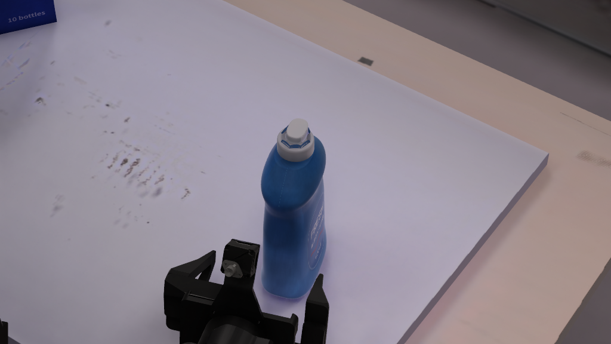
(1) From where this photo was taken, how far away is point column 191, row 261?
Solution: It's roughly 1.33m from the lens.
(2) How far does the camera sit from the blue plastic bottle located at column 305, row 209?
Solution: Around 1.35m.
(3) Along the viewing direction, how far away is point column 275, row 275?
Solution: It's about 1.40m away.
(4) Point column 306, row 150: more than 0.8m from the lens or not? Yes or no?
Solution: yes
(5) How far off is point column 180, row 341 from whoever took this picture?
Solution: Around 1.31m.
